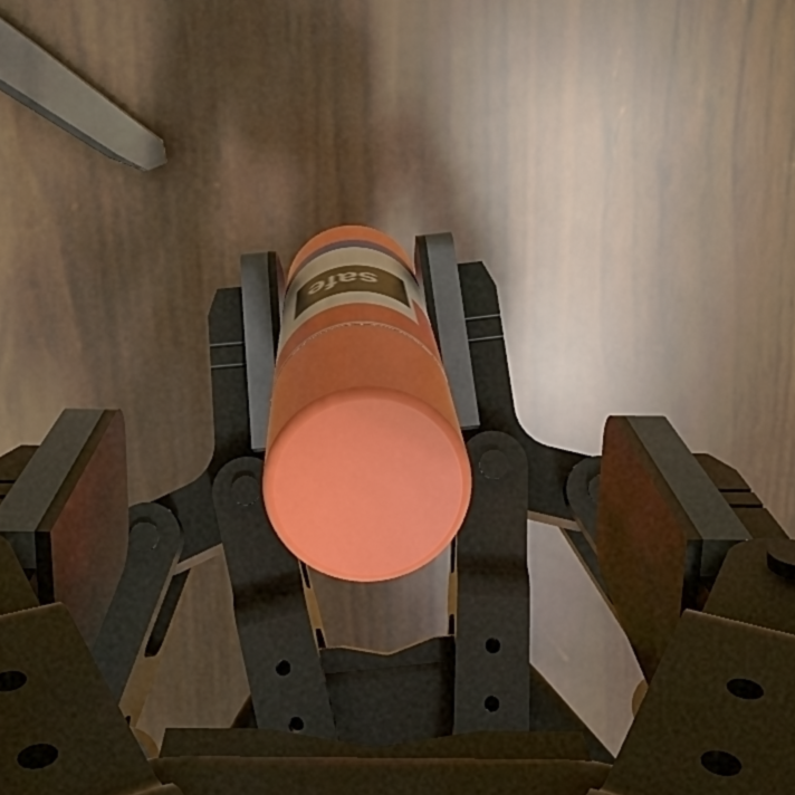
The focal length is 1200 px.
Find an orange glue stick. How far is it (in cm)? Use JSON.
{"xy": [357, 264], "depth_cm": 21.3}
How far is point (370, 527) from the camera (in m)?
0.153
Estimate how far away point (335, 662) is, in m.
0.202
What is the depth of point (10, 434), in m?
0.348
